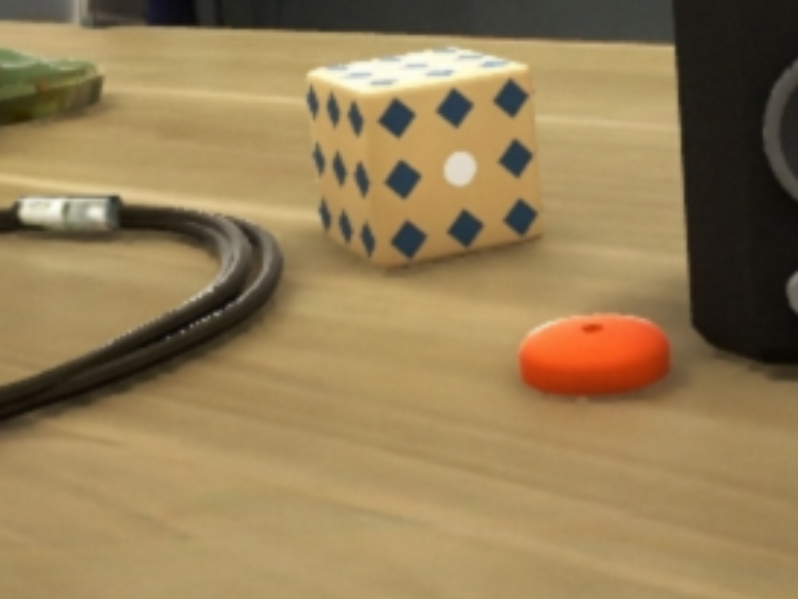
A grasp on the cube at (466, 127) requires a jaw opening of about 7 centimeters.
